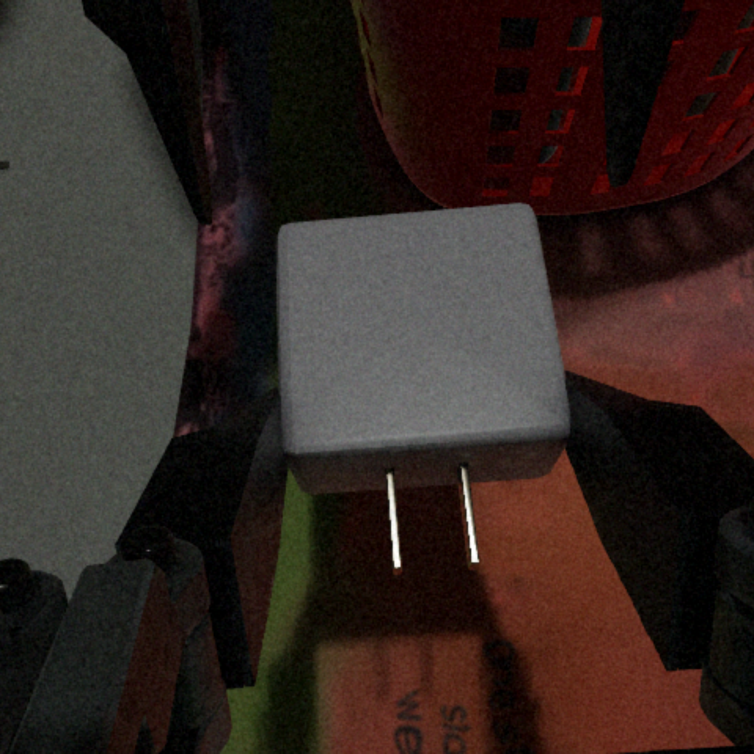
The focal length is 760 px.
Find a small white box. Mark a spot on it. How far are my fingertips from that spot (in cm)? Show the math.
Where the fingertips would meet: at (418, 392), depth ≈ 13.9 cm
Small white box: at (380, 363), depth ≈ 12.7 cm
Ahead = object depth − fingertip depth = 12.7 − 13.9 = -1.2 cm
Right of the fingertips ≈ -0.7 cm
Down from the fingertips ≈ -0.5 cm
Total distance = √(ahead² + right² + down²) = √((-1.2)² + (-0.7)² + (-0.5)²) = 1.5 cm
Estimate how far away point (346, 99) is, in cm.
31.6
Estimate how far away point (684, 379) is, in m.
0.26
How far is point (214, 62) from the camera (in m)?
0.33
